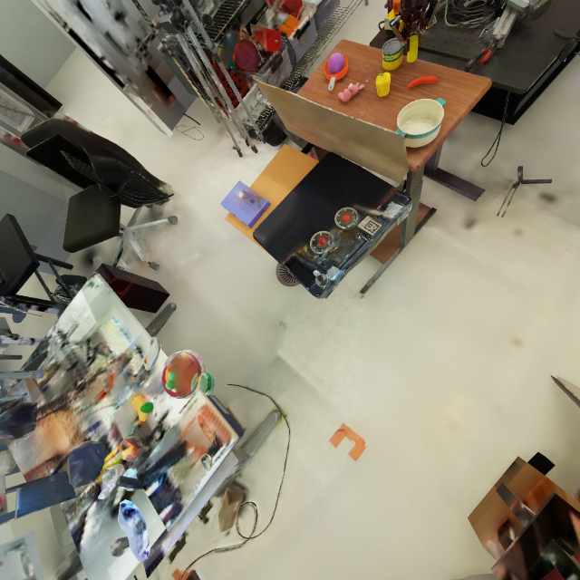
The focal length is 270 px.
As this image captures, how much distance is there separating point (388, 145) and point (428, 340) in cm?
99.1

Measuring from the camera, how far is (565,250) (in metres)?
1.266

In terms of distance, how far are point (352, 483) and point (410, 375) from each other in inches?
23.76

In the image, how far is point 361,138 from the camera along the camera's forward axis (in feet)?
2.721

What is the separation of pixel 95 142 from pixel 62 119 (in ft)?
0.567

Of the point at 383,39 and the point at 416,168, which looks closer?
the point at 416,168

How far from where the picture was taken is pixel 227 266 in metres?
1.916

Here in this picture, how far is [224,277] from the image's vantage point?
74.93 inches

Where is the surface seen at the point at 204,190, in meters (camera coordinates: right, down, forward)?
(-0.696, -0.806, 2.190)

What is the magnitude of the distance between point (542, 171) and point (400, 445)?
155.8cm

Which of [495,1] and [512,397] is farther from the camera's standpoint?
[512,397]

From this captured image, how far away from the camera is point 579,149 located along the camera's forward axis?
4.432 feet

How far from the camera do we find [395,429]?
4.332ft

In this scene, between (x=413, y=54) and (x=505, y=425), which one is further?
(x=505, y=425)

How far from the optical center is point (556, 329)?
1.205 meters

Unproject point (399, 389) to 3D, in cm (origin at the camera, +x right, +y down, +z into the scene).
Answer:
(55.0, 50.0, 135.8)

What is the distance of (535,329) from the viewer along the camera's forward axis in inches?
48.47
